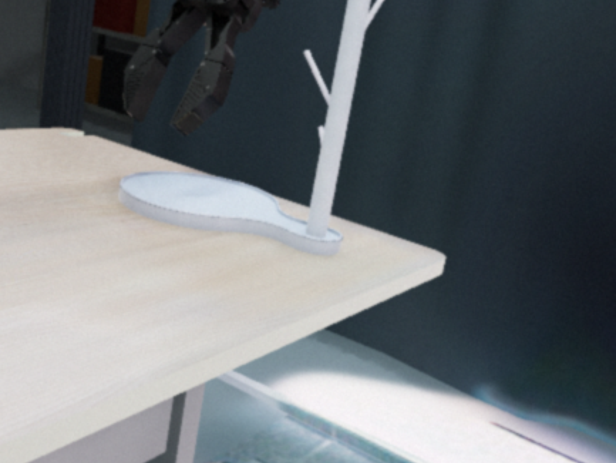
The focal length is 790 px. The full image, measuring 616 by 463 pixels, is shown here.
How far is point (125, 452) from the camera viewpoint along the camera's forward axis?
867mm

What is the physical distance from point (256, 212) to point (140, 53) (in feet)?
0.670

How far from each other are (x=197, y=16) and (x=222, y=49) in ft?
0.214

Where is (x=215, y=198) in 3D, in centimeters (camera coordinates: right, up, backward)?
(-9.8, 3.5, -83.7)

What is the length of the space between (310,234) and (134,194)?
7.29 inches

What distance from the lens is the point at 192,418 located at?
923mm

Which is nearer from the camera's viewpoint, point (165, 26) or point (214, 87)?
point (214, 87)

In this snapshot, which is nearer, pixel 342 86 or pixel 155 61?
pixel 342 86

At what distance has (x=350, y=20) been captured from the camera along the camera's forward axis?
710 millimetres

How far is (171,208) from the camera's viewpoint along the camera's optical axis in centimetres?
76.0

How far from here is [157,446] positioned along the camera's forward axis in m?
0.912

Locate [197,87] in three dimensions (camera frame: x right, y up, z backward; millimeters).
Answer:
(-109, 141, -771)

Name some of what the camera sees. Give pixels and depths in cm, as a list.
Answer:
- white stand (189, 190): 85.2 cm

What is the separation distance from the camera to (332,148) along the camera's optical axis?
741 millimetres

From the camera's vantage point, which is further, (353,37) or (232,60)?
(232,60)

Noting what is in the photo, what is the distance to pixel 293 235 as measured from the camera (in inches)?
29.82

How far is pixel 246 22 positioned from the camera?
0.810 m

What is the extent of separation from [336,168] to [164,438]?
1.294 ft
